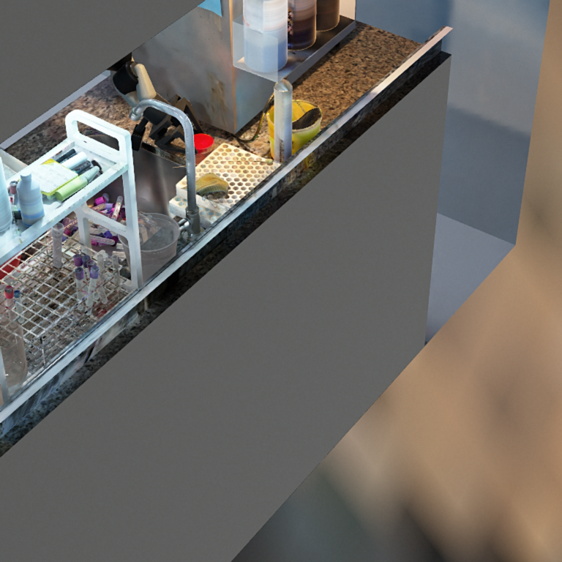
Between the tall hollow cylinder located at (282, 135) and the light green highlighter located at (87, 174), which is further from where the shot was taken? the tall hollow cylinder
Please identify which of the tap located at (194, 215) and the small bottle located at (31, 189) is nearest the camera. the small bottle
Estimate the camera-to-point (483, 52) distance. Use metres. 4.11 meters
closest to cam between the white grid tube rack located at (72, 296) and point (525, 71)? the white grid tube rack located at (72, 296)
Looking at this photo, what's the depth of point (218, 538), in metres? 3.42 meters
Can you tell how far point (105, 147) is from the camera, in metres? 2.62 meters
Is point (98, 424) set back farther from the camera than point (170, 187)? no
